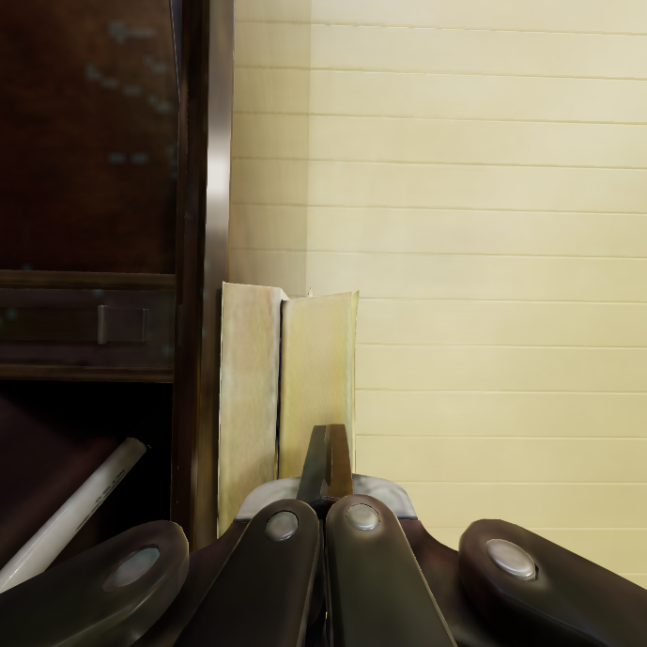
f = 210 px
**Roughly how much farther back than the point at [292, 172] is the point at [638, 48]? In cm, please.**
About 15.7 centimeters

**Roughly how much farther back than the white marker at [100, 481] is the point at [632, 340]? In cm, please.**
About 21.8 centimeters

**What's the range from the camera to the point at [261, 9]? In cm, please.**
About 14.5 centimeters

